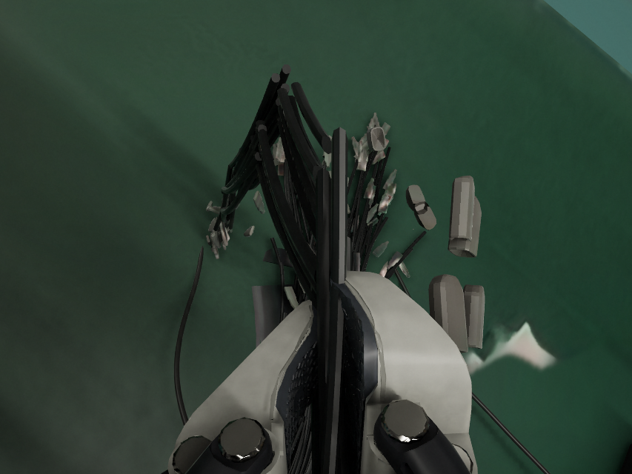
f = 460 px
Prompt: Estimate how far from the lens pixel (374,41) is.
Response: 58.2 cm

Prompt: Work out how far pixel (376,189) is from the camera's viewpoint.
Response: 49.0 cm

Prompt: How far is pixel (48,207) from me, looking through this camera?
Response: 38.9 cm

Prompt: closer one? pixel (9,261) / pixel (582,195)
Response: pixel (9,261)

